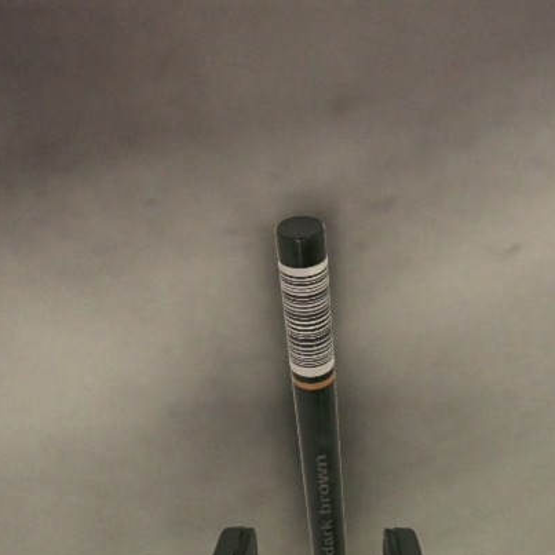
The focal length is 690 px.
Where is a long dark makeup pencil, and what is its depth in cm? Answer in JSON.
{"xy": [311, 398], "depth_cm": 16.8}
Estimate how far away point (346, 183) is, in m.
0.15
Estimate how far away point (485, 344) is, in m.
0.17
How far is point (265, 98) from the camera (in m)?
0.14
